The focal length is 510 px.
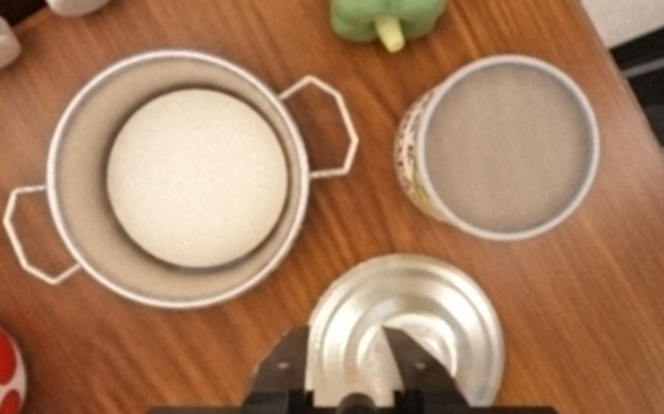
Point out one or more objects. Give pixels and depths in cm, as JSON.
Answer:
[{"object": "pot", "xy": [227, 182], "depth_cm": 22.6}]

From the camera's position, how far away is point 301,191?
193 mm

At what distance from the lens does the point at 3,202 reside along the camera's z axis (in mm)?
225

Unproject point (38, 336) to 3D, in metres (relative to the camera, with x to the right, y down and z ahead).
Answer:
(-0.133, 0.059, 0.230)

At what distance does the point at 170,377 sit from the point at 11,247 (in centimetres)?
9.3

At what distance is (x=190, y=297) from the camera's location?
19.8cm

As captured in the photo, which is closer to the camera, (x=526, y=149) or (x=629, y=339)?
(x=526, y=149)

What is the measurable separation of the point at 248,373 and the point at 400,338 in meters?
0.11

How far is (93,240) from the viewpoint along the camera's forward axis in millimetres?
204

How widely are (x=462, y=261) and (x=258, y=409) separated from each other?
14.5 centimetres

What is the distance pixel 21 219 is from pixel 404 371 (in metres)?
0.19

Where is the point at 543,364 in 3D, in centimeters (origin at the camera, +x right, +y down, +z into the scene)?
(9.8, 7.3, 24.0)

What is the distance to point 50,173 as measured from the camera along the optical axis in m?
0.19

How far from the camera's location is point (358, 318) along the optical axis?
22.3cm

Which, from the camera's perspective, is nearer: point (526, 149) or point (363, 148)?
point (526, 149)

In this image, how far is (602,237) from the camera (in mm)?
236

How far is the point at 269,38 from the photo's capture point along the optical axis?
224mm
